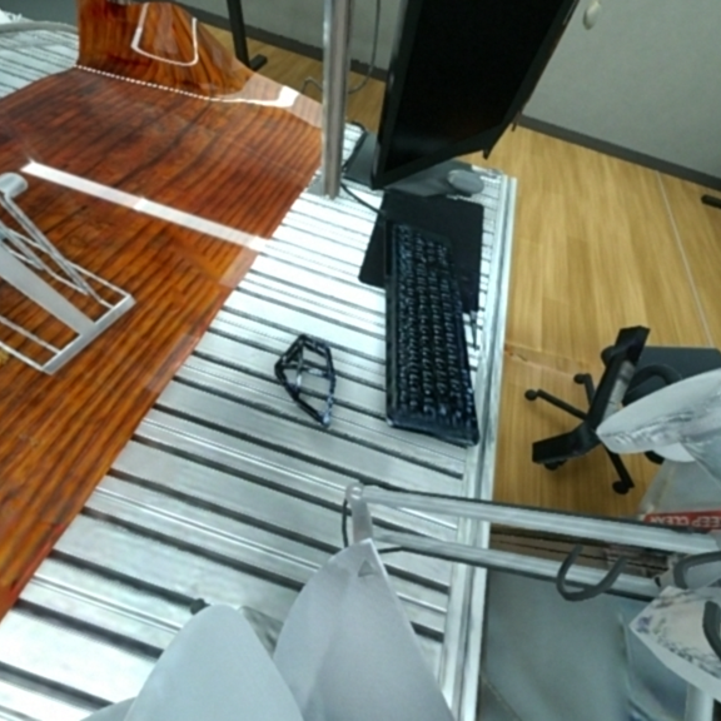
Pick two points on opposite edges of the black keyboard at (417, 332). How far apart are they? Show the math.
Physical size ≈ 12.6 cm
Edge pixels: (385, 332), (465, 332)
Apparent size = 465 - 385 = 80 px
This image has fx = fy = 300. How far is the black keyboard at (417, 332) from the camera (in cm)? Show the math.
Distance = focal length × physical size / apparent size = 300 × 12.6 / 80 = 47.2 cm
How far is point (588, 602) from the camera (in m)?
0.592
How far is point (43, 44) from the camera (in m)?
0.684
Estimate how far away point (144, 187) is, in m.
0.526
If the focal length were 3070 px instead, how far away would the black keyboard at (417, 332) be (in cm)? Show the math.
Distance = focal length × physical size / apparent size = 3070 × 12.6 / 80 = 483.5 cm
